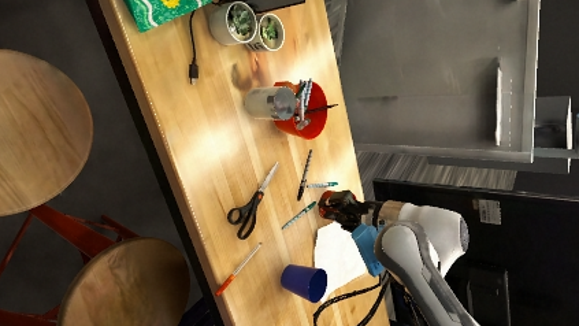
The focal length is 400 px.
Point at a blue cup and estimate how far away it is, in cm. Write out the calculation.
Location: (307, 282)
Edge pixels: (284, 269), (325, 289)
Size in the image = sqrt((325 - 284)^2 + (289 - 269)^2) = 46 px
Actual size ≈ 11.4 cm
Depth = focal length * actual size / size in the image = 400 * 11.4 / 46 = 99.1 cm
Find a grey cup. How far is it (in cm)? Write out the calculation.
Location: (282, 106)
Edge pixels: (245, 103), (297, 103)
Size in the image = 297 - 245 = 52 px
Actual size ≈ 11.2 cm
Depth = focal length * actual size / size in the image = 400 * 11.2 / 52 = 86.2 cm
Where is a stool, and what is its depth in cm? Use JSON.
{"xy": [145, 282], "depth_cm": 102.5}
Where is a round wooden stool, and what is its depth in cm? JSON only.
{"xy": [3, 145], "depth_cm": 77.5}
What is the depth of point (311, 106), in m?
1.012
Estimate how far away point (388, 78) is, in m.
2.262
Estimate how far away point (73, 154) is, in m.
0.877
